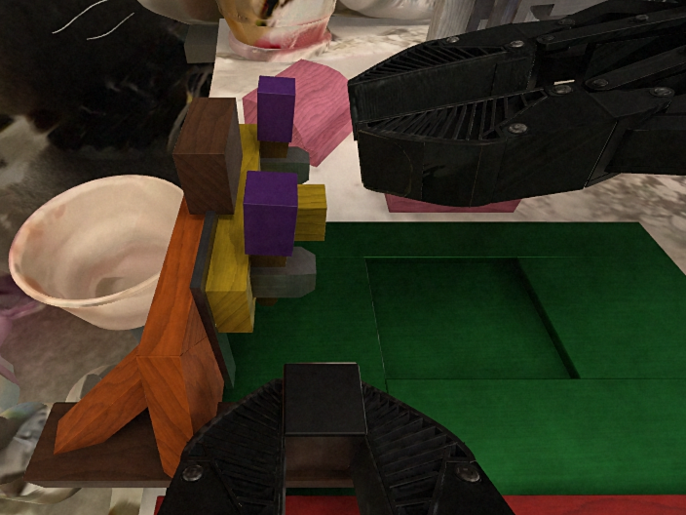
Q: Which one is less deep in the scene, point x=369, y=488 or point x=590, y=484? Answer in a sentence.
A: Pretty sure it's point x=369, y=488.
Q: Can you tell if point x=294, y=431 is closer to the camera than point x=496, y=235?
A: Yep
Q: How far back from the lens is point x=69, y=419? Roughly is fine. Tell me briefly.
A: 5 inches, roughly.
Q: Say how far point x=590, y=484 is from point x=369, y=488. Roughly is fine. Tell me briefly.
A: Looks like 5 inches.
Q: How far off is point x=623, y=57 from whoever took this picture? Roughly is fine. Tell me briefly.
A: Approximately 6 inches.
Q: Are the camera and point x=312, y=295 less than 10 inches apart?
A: Yep
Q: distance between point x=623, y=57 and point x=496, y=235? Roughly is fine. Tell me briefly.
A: Best guess: 5 inches.
